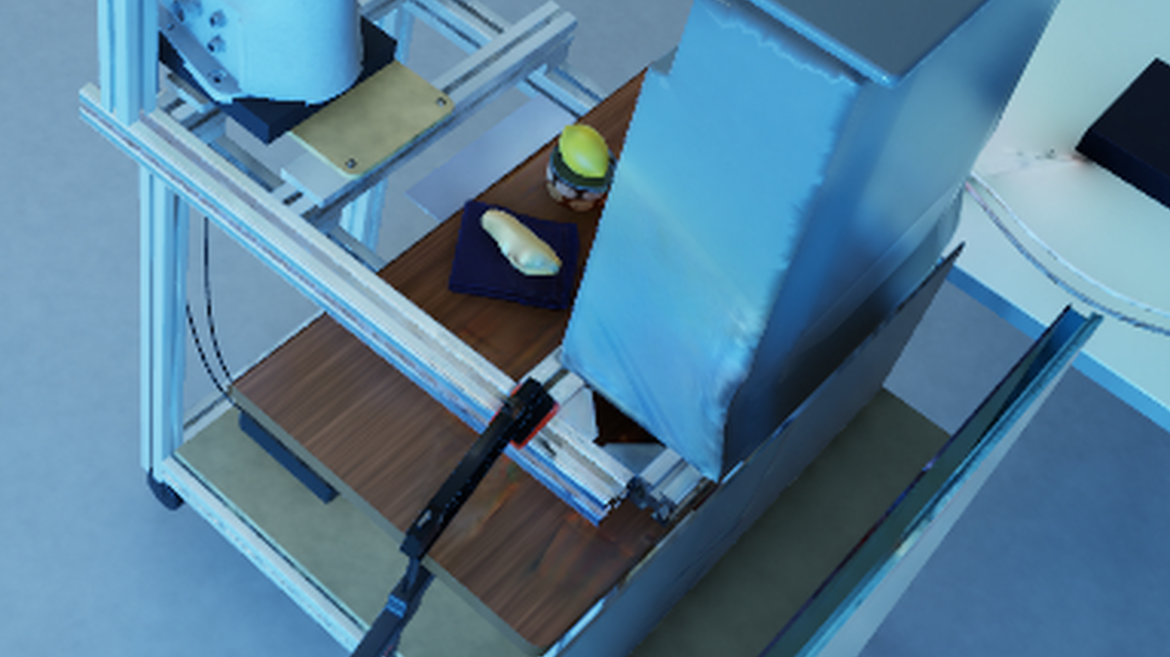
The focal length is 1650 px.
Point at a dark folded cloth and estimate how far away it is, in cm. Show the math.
Position in the image: (471, 267)
Edge pixels: (455, 244), (576, 268)
Size in the image = √((576 − 455)² + (268 − 244)²) = 123 px
True size ≈ 11.3 cm
Distance = focal length × true size / size in the image = 1650 × 11.3 / 123 = 151.6 cm
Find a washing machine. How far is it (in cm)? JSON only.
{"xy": [890, 44], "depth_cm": 100.9}
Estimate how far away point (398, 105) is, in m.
1.538
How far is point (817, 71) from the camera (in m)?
1.016
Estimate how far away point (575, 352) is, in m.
1.363
